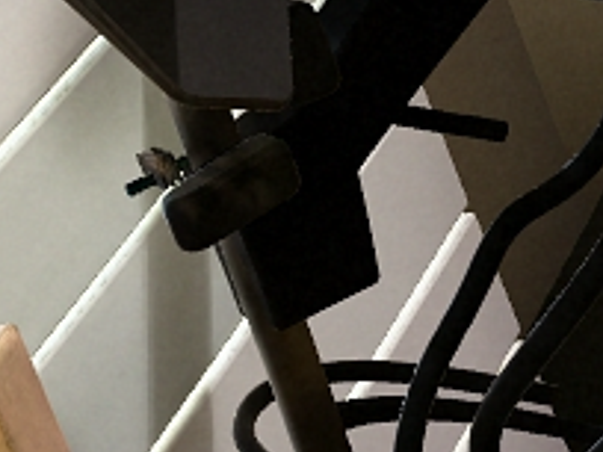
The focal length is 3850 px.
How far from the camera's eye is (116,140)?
1.590 meters

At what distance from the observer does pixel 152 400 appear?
1567mm

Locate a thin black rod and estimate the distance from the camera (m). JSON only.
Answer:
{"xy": [498, 131], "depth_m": 0.982}

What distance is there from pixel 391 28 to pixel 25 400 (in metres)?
0.255

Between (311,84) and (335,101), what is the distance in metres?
0.092

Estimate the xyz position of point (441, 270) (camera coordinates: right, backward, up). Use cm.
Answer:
(6.8, -186.9, -2.1)

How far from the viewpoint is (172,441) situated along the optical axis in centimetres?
157.7

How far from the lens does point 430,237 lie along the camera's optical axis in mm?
1866

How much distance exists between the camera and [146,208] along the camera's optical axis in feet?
5.249

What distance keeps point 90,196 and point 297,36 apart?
72.1cm

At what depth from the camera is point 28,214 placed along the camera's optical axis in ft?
4.943

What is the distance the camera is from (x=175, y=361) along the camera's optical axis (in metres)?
1.594

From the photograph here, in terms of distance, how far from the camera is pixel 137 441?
1547 millimetres

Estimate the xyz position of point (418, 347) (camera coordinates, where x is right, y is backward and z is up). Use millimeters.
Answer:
(55, -1821, -57)
